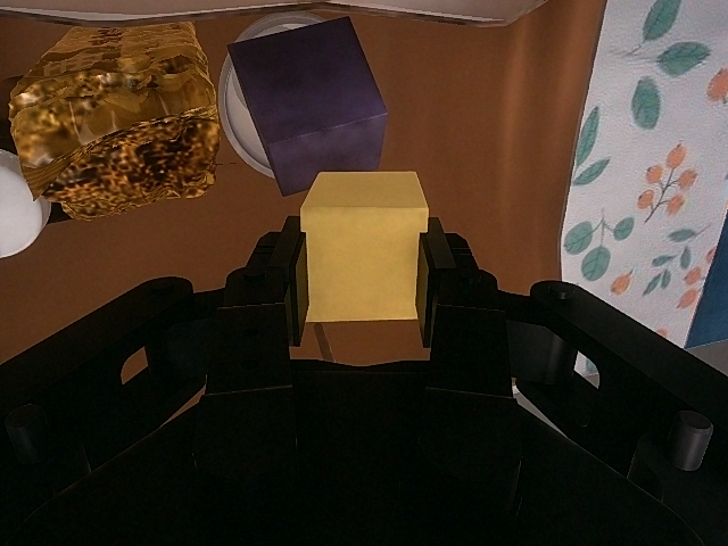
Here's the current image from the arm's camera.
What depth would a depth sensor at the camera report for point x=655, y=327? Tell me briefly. Somewhere near 56.1 centimetres.
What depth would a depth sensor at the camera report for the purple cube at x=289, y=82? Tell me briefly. Somewhere near 21.8 centimetres.
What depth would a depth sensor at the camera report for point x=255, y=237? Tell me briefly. Somewhere near 26.1 centimetres.
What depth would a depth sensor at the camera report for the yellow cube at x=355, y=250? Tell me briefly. Somewhere near 14.5 centimetres.
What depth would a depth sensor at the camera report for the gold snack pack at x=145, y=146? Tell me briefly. Somewhere near 16.3 centimetres.
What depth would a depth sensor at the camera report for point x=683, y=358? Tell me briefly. Somewhere near 9.1 centimetres.
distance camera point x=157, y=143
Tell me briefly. 16.4 centimetres or so.
